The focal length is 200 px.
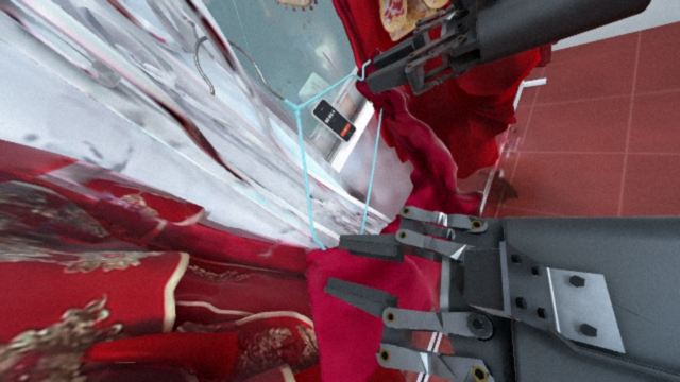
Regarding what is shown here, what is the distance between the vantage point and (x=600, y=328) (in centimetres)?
7.8

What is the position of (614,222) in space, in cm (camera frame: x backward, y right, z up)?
(-9.4, 12.6, -1.4)

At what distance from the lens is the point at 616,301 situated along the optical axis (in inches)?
3.17

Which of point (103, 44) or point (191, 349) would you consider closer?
point (103, 44)

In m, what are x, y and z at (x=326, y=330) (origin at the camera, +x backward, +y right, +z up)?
(-0.183, -0.012, -0.125)

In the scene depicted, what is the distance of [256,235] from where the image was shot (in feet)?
1.561

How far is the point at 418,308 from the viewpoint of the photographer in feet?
0.829

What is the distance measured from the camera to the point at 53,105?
0.268 meters

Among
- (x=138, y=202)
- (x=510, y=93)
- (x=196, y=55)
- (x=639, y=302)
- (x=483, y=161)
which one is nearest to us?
(x=639, y=302)

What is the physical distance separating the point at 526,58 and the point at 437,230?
0.648m

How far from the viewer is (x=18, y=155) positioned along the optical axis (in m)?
0.239

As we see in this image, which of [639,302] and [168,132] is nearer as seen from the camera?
[639,302]

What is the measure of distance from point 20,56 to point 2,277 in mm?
323

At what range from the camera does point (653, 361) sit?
70 mm

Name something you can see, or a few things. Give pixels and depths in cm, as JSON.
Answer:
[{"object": "light blue wire", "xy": [296, 108], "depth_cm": 18.8}, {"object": "black phone", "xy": [339, 128], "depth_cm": 73.5}]

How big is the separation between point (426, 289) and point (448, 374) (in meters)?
0.173

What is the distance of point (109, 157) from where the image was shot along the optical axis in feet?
1.067

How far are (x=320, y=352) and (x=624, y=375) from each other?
0.182m
